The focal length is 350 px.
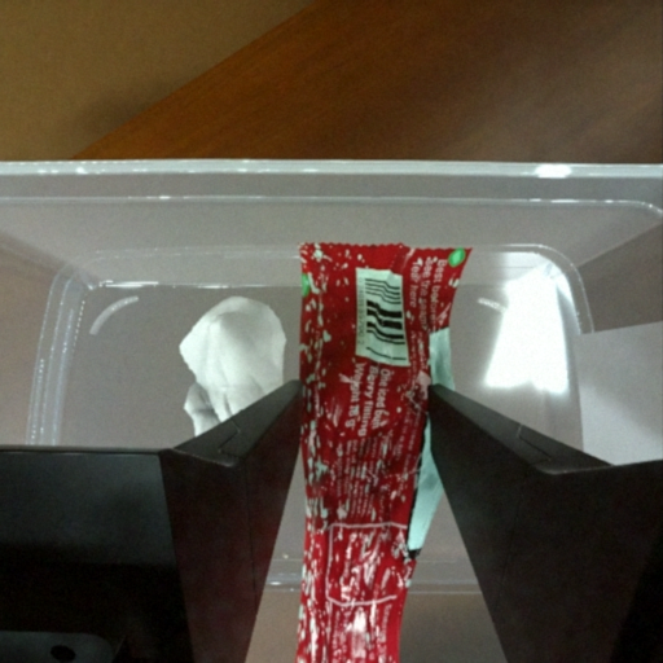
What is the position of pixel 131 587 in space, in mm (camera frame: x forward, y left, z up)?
(38, 22, -28)

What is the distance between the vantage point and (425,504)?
95mm

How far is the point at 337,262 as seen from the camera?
11.7cm

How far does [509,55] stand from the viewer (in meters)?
0.248

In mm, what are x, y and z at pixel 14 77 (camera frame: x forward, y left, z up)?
(191, 173, 139)

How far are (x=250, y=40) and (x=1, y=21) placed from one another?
0.144 m

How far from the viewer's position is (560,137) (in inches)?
9.34

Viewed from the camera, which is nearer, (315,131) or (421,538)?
(421,538)

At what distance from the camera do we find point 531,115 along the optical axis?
0.240 m

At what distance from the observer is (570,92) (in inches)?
9.53

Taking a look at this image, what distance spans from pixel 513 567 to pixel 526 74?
0.306m

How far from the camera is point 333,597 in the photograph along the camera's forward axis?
9.6 cm

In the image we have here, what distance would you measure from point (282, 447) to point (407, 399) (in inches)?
1.57

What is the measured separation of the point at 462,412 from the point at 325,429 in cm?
4.0

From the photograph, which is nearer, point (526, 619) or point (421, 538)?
point (526, 619)

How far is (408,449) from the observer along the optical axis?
0.099 m

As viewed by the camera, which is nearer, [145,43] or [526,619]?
[526,619]
